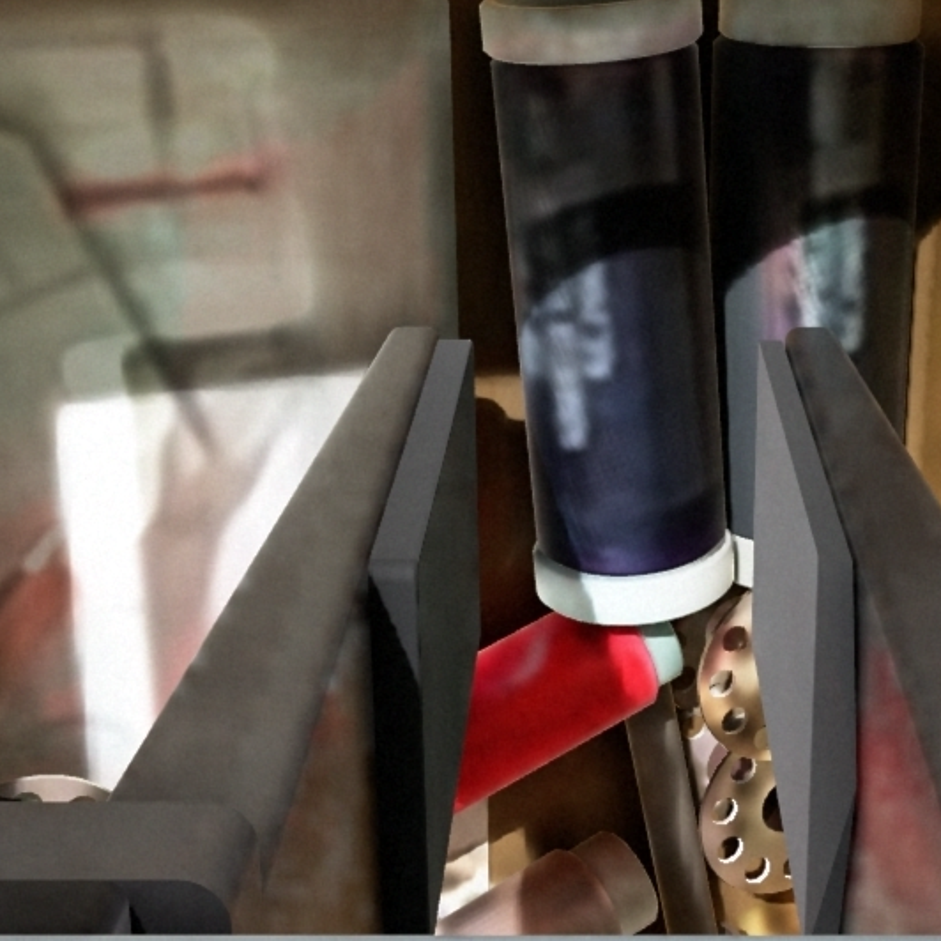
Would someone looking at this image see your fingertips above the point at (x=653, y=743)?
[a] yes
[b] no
a
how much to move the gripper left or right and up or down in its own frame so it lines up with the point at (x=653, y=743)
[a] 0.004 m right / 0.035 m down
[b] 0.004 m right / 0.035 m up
a
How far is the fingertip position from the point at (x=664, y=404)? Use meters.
0.010 m
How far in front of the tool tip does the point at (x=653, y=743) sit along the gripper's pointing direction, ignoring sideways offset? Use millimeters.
19 mm
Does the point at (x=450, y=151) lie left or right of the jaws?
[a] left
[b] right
a
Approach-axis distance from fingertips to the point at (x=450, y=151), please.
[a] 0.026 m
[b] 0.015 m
b
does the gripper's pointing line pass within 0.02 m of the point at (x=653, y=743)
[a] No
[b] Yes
a
